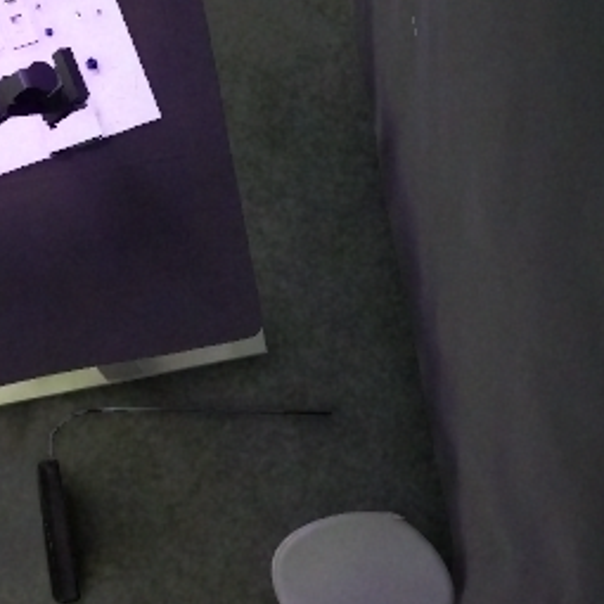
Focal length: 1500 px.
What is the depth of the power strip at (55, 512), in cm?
328.8
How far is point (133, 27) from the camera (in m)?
2.862
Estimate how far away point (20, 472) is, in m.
3.385
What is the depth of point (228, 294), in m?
2.769
